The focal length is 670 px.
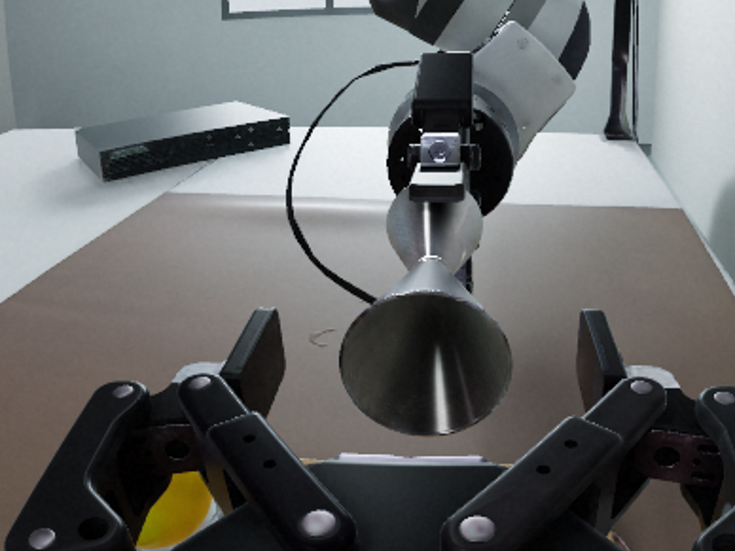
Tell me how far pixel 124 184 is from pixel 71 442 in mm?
1056

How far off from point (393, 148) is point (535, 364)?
10.17 inches

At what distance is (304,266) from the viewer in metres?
0.760

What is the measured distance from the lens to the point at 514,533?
9.9cm

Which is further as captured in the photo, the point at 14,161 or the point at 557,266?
the point at 14,161

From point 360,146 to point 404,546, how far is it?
120.0 cm

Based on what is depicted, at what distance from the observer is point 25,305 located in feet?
2.248

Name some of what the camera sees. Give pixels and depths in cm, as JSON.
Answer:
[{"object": "silver metal jigger", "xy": [438, 345], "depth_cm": 21.9}, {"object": "flat electronic box", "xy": [103, 154], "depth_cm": 109.3}]

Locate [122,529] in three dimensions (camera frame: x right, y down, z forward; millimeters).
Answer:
(-44, 45, 108)

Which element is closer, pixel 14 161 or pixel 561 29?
pixel 561 29

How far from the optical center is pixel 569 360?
0.548 m

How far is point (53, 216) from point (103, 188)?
0.470 feet

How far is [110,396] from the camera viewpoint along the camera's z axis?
146mm

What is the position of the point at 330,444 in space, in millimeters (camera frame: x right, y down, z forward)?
(-28, 121, 472)

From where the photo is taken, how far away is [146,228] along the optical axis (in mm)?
897

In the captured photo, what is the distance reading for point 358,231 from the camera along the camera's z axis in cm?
84.7

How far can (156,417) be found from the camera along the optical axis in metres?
0.147
